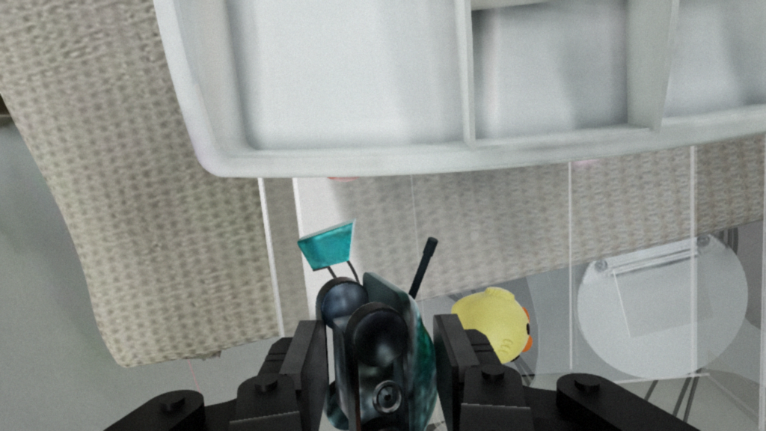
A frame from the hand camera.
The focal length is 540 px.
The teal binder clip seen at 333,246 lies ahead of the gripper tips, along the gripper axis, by 11 centimetres.
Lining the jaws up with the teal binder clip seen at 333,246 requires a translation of 2 centimetres to the left and 1 centimetre up.
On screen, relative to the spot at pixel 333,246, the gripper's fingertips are lower.
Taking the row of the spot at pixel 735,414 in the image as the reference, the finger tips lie above it.
